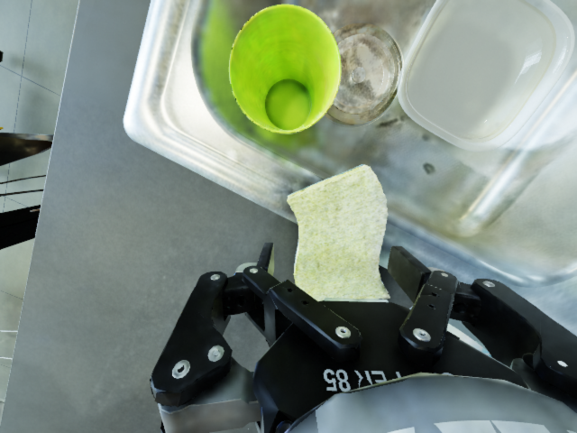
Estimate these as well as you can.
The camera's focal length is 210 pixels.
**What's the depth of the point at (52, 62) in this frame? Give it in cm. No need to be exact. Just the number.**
91

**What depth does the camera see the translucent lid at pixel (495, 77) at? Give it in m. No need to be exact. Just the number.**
0.24

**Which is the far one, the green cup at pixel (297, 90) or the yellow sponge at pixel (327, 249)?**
green cup

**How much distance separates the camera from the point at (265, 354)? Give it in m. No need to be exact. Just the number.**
0.07

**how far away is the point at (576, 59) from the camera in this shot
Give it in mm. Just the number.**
252

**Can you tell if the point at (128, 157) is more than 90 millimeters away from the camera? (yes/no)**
Yes

